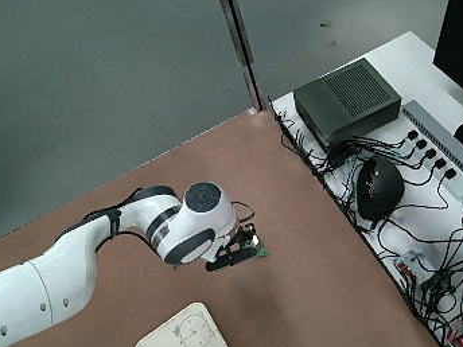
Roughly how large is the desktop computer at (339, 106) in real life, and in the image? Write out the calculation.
Physical size ≈ 31.6 cm
Endpoints: (305, 124), (387, 83)
Apparent size = sqrt((387 - 305)^2 + (124 - 83)^2) = 92 px
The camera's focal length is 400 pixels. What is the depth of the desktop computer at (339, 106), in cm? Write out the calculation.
Distance from the camera = focal length * physical size / apparent size = 400 * 31.6 / 92 = 137.4 cm
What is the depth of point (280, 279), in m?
1.156
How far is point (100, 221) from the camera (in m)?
0.735
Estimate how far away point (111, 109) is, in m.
2.637
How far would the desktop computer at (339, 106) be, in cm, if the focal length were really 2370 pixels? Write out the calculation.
Distance from the camera = focal length * physical size / apparent size = 2370 * 31.6 / 92 = 814.0 cm
